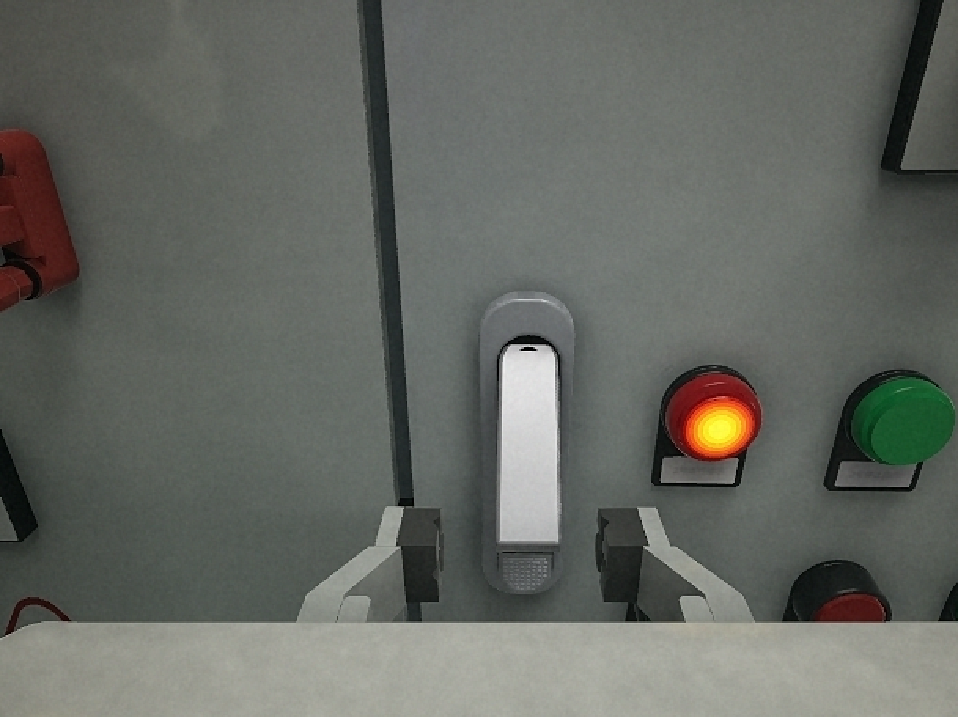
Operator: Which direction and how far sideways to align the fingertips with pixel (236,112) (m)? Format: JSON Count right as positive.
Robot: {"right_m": -0.079}
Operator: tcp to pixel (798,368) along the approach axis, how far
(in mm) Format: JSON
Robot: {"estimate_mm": 54}
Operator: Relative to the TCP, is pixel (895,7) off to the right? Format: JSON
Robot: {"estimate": true}
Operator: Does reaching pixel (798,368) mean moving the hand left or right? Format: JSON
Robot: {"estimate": "right"}
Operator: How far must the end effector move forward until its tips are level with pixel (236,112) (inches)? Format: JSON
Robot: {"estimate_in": 2.3}
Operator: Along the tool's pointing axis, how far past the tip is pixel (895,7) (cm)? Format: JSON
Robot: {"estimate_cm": 5.4}
